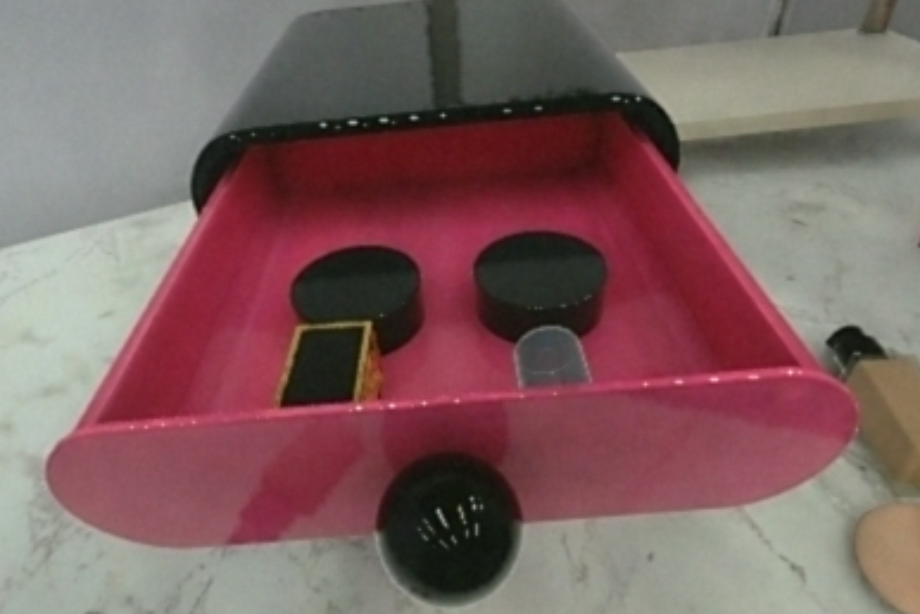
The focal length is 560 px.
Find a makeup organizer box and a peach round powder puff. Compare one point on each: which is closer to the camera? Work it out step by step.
Makeup organizer box: at (709, 405), depth ≈ 11.5 cm
Peach round powder puff: at (895, 546), depth ≈ 24.8 cm
Comparison: 11.5 < 24.8
Answer: makeup organizer box
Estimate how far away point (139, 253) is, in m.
0.51
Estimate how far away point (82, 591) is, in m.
0.27
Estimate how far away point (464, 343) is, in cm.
18.8
